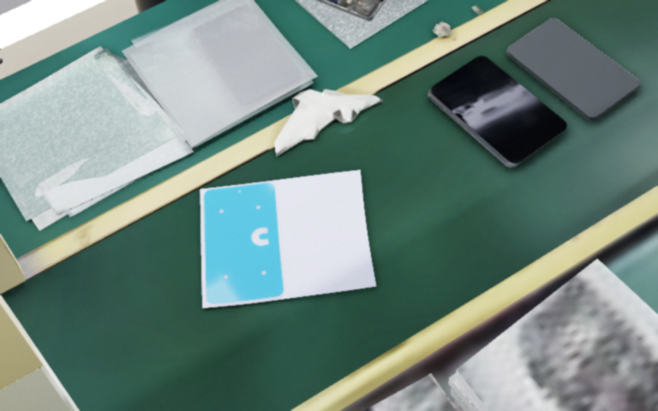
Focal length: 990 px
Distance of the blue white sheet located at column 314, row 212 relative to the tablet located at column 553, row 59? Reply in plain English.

About 1.6 ft, straight-line.

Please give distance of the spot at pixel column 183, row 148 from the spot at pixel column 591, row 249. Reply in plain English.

It comes to 2.1 ft.

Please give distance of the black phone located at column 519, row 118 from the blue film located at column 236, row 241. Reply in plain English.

~1.6 ft

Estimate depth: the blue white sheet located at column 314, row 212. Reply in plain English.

Looks like 4.9 ft.

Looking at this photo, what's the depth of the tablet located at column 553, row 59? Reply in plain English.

Roughly 5.3 ft.

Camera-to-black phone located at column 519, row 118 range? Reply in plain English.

Around 5.1 ft.

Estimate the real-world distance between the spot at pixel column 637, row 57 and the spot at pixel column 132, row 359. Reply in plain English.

About 3.1 ft apart.

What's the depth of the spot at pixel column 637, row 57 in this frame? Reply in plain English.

The spot at pixel column 637, row 57 sits about 5.3 ft away.

